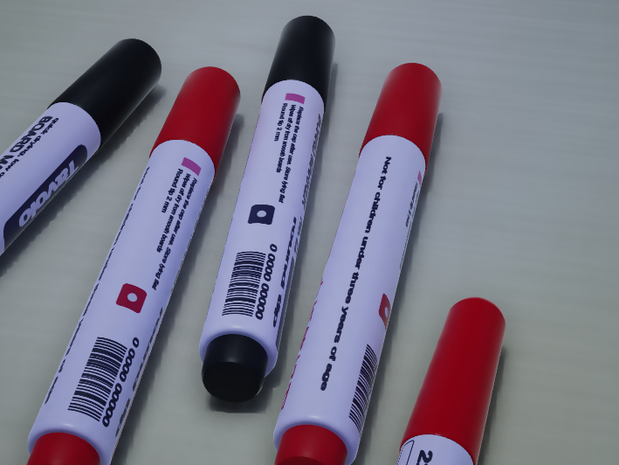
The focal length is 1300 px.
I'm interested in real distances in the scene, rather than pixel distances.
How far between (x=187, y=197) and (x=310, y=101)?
51 mm

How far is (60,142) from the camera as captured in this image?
0.334 m

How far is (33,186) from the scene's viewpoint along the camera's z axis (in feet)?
1.059

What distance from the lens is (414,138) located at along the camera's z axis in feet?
1.077

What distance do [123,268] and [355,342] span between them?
0.057 metres

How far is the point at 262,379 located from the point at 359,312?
25 mm

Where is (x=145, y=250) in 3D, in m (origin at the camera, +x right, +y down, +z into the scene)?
(-0.037, 0.004, 0.294)

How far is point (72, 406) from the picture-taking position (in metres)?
0.255

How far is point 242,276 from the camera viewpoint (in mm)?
286

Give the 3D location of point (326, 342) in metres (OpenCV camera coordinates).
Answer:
(0.003, 0.023, 0.268)

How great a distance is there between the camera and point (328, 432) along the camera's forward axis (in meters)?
0.251

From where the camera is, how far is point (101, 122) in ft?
1.138

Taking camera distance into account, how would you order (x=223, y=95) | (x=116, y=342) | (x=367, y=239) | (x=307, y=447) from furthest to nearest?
(x=223, y=95) > (x=367, y=239) > (x=116, y=342) > (x=307, y=447)

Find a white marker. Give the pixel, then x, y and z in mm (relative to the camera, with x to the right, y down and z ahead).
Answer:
(110,322), at (-42, 19, 275)

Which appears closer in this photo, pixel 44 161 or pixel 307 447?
pixel 307 447

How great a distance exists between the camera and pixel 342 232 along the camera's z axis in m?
0.300

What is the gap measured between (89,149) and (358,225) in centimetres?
8.5

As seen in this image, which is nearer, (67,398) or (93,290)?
(67,398)
